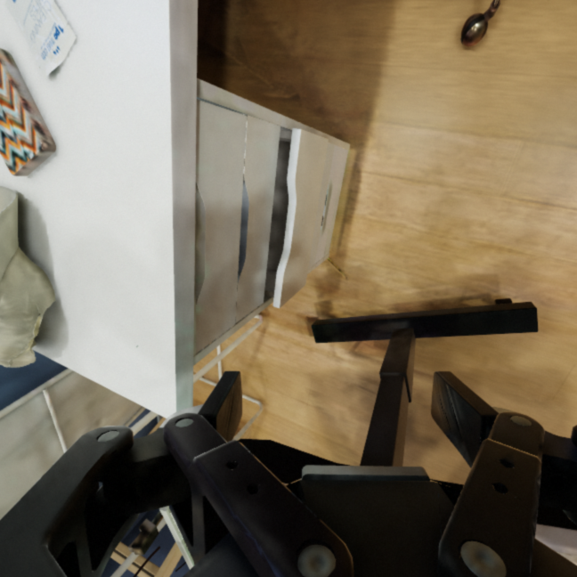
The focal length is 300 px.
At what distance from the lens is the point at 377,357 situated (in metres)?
1.09

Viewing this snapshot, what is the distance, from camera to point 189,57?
0.28 metres

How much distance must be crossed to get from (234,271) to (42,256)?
0.845 feet

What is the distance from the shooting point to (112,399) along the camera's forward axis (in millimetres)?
1158

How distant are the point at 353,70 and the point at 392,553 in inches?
41.13

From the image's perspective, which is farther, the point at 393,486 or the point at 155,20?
the point at 155,20

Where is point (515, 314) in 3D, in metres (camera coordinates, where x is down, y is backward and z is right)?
(0.068, -0.733, 0.586)

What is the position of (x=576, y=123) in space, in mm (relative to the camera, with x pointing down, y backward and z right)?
(-395, -675, 692)

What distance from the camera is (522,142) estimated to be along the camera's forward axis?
0.73 metres

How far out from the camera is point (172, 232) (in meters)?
0.32

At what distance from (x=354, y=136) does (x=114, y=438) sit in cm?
98.2

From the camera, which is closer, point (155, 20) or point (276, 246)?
point (155, 20)

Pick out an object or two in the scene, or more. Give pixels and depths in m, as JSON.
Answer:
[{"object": "white sachet", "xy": [39, 14], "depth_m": 0.296}, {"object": "desk drawer", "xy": [261, 144], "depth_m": 0.454}]

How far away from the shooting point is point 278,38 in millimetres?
898

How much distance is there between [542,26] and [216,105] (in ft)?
2.70

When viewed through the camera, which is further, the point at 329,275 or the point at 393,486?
the point at 329,275

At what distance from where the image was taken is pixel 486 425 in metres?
0.09

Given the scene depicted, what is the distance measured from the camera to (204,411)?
3.95 inches
